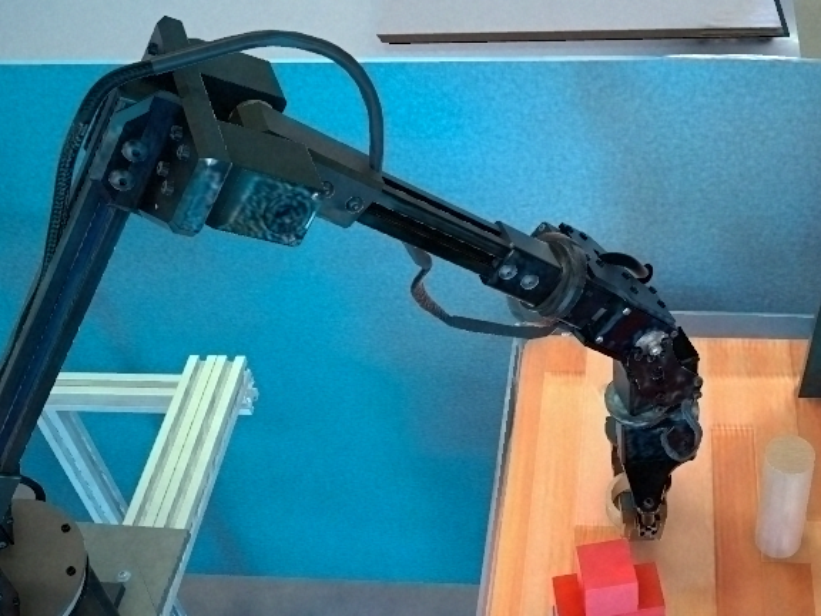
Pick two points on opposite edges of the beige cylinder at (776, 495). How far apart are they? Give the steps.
Actual span ≈ 2.9 cm
Opposite edges: (759, 493), (807, 499)
Span in the image = √((807 − 759)² + (499 − 493)²) = 48 px
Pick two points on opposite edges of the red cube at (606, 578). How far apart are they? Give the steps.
Actual span ≈ 3.1 cm
Opposite edges: (578, 583), (635, 574)
Span in the image = √((635 − 578)² + (583 − 574)²) = 58 px
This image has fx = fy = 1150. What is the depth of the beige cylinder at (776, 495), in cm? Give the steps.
Distance from the camera = focal length × actual span / span in the image = 1150 × 2.9 / 48 = 69.5 cm
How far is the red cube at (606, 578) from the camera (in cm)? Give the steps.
Distance from the camera = focal length × actual span / span in the image = 1150 × 3.1 / 58 = 61.5 cm
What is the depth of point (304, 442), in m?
1.160
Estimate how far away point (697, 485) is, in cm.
77.1
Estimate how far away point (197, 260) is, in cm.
94.6
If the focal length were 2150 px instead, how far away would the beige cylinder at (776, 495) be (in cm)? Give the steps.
Distance from the camera = focal length × actual span / span in the image = 2150 × 2.9 / 48 = 129.9 cm
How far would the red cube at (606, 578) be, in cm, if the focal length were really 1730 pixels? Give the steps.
Distance from the camera = focal length × actual span / span in the image = 1730 × 3.1 / 58 = 92.5 cm
